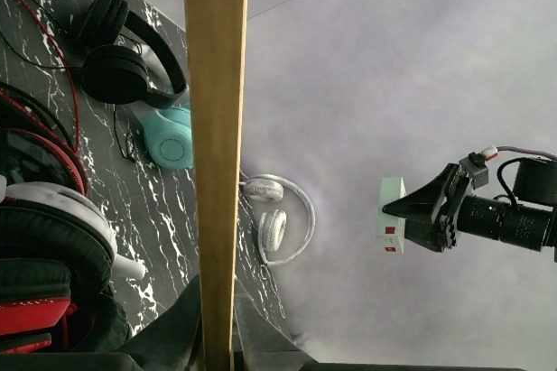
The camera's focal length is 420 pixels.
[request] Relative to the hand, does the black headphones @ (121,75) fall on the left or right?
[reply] I'm going with left.
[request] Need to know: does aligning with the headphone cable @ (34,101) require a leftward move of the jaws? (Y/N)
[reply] Y.
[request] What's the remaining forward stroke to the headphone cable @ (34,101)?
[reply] Around 25.0 cm to go.
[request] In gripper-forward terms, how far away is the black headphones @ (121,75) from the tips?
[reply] About 33.4 cm, forward only.
